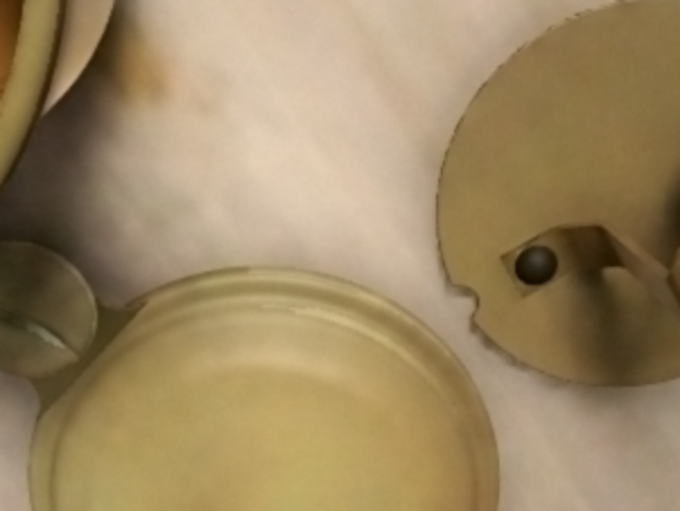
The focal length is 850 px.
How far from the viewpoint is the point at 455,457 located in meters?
0.132

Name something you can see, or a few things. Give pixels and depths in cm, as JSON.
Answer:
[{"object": "olive lid", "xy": [678, 197], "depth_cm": 12.5}]

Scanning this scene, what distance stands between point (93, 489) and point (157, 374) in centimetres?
2.1

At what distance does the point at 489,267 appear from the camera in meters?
0.127

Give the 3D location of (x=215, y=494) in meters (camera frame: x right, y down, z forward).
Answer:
(-0.018, 0.035, 0.128)

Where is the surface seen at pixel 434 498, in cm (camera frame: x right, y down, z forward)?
(1.4, 3.6, 13.2)

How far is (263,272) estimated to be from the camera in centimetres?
12.5

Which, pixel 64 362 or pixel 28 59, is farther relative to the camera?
pixel 64 362

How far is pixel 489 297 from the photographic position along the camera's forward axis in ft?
0.423

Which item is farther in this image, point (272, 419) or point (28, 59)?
point (272, 419)

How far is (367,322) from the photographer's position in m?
0.127

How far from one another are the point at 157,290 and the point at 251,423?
0.078ft

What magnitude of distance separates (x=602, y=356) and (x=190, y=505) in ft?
0.215

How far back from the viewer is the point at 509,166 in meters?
0.122

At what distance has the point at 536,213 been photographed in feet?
0.409

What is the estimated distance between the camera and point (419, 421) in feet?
0.422
